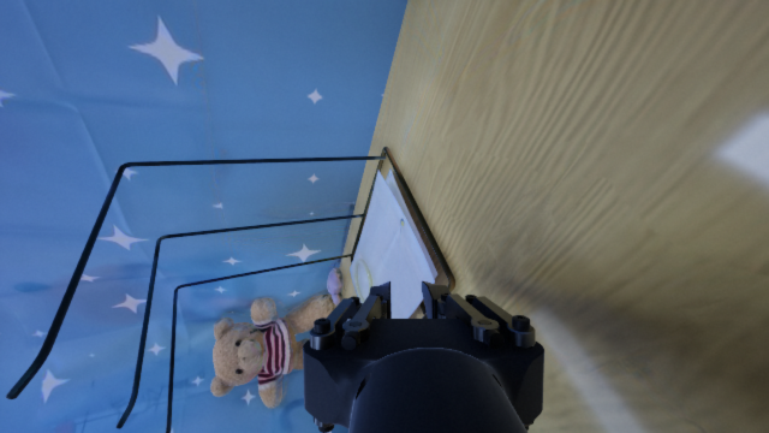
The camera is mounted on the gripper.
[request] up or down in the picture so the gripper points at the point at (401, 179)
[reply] up
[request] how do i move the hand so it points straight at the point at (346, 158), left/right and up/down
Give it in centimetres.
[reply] 6.8 to the left; 11.7 up
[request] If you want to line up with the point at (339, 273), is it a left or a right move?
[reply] left
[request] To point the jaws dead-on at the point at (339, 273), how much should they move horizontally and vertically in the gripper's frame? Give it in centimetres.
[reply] 12.4 to the left; 10.3 down
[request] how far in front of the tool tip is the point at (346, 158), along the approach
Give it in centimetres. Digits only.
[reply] 15.8
